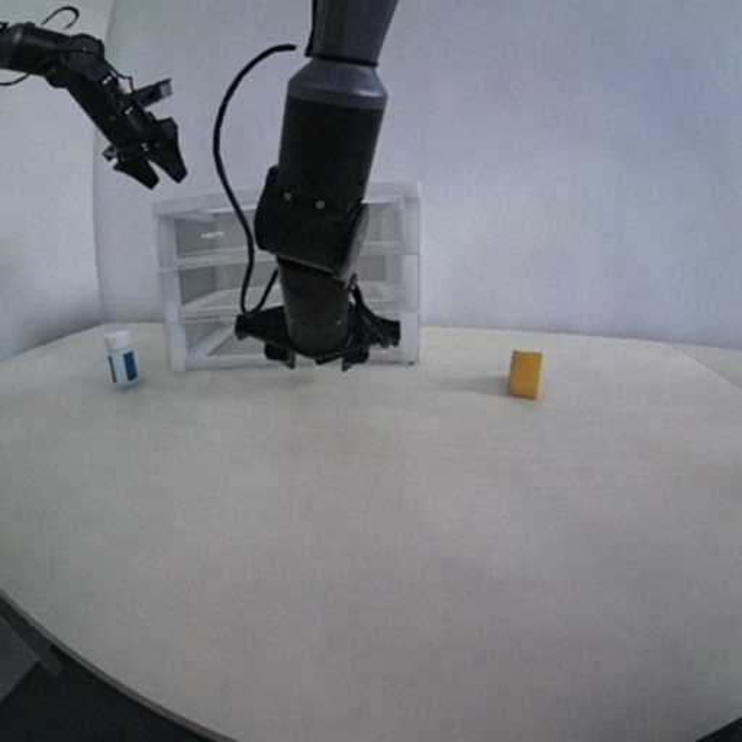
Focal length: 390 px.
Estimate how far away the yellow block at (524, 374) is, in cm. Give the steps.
Actual size ~ 5.0 cm
Edges: (521, 398), (527, 352)
Apparent size = sqrt((527 - 521)**2 + (398 - 352)**2) = 46 px
Depth = focal length * actual size / apparent size = 390 * 5.0 / 46 = 42.4 cm
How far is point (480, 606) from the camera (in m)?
0.157
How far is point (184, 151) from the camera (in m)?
0.705
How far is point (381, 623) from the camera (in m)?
0.151
